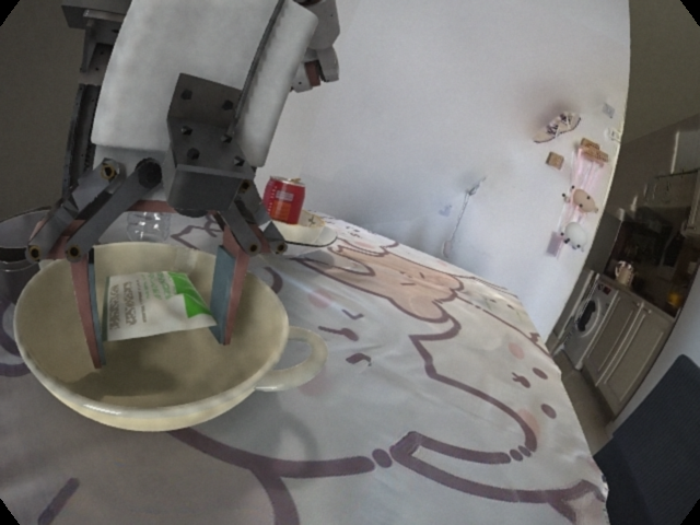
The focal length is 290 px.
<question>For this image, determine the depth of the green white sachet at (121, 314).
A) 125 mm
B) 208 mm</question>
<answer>A</answer>
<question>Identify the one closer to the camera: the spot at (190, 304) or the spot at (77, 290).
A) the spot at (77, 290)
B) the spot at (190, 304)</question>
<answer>A</answer>
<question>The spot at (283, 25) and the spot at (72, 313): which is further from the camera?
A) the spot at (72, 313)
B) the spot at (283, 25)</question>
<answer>A</answer>
